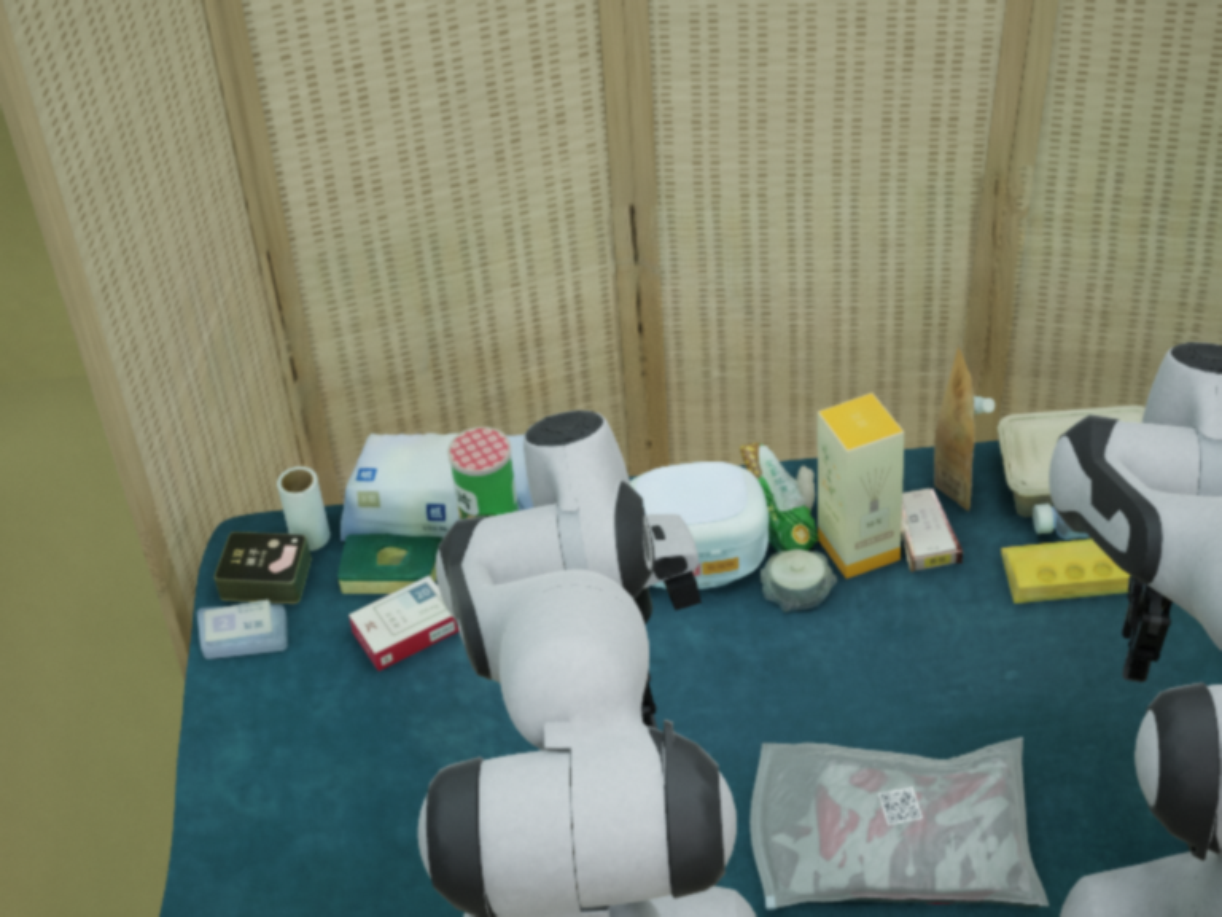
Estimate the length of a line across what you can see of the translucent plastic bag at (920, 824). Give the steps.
Actual size ≈ 27.7 cm
Edges: (751, 829), (1025, 822)
Size in pixels = sqrt((1025 - 751)^2 + (829 - 822)^2) = 274 px
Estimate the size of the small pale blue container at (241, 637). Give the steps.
Actual size ≈ 10.1 cm
Edges: (199, 633), (287, 624)
Size in pixels = sqrt((287 - 199)^2 + (633 - 624)^2) = 88 px
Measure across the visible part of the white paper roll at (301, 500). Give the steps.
Actual size ≈ 10.5 cm
Edges: (294, 468), (314, 550)
Size in pixels = sqrt((314 - 294)^2 + (550 - 468)^2) = 84 px
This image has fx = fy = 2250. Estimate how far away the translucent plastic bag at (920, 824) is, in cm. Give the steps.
Depth = focal length * actual size / size in pixels = 2250 * 27.7 / 274 = 227.5 cm
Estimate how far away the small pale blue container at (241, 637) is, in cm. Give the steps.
Depth = focal length * actual size / size in pixels = 2250 * 10.1 / 88 = 258.2 cm
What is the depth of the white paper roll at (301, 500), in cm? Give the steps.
Depth = focal length * actual size / size in pixels = 2250 * 10.5 / 84 = 281.2 cm
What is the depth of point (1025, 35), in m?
2.80
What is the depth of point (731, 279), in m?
3.13
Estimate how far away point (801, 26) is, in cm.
282.3
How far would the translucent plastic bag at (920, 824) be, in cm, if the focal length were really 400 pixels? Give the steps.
Depth = focal length * actual size / size in pixels = 400 * 27.7 / 274 = 40.4 cm
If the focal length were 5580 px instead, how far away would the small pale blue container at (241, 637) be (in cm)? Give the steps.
Depth = focal length * actual size / size in pixels = 5580 * 10.1 / 88 = 640.4 cm
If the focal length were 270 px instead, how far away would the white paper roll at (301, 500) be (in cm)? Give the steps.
Depth = focal length * actual size / size in pixels = 270 * 10.5 / 84 = 33.8 cm
